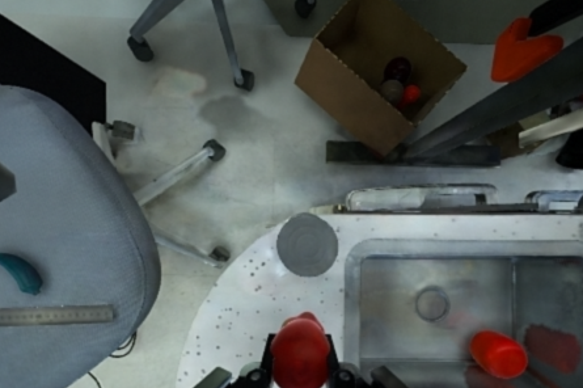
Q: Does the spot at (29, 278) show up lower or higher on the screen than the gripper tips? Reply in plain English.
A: The spot at (29, 278) is higher in the image.
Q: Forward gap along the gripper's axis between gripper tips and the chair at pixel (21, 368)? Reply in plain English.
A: The approach-axis offset between the TCP and the chair at pixel (21, 368) is 14.1 cm.
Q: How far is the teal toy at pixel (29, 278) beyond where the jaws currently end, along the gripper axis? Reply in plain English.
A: Looking down the gripper's axis, the fingertips are behind the teal toy at pixel (29, 278) by 12.6 cm.
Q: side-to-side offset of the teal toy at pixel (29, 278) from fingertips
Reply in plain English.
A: The lateral offset of the teal toy at pixel (29, 278) from the gripper fingertips is 35.9 cm to the left.
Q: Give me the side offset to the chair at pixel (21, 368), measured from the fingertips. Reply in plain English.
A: The left/right displacement of the chair at pixel (21, 368) relative to the tool tip is 38.7 cm to the left.
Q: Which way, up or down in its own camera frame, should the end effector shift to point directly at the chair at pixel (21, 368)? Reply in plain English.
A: Going by the hand-eye camera, the hand must shift toward the chair at pixel (21, 368) down.
